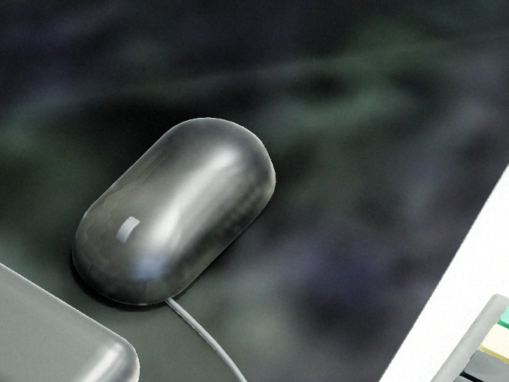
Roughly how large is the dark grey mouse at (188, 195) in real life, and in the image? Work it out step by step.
Actual size ≈ 11.1 cm
Edge pixels: (95, 289), (252, 132)
Size in pixels = √((252 − 95)² + (289 − 132)²) = 222 px
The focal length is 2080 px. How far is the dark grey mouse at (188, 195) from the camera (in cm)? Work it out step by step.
Depth = focal length × actual size ÷ size in pixels = 2080 × 11.1 ÷ 222 = 104.0 cm
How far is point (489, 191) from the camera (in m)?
1.023
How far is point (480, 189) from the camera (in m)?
1.023
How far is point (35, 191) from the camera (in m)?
1.020
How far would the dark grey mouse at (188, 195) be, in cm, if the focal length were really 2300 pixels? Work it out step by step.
Depth = focal length × actual size ÷ size in pixels = 2300 × 11.1 ÷ 222 = 115.0 cm
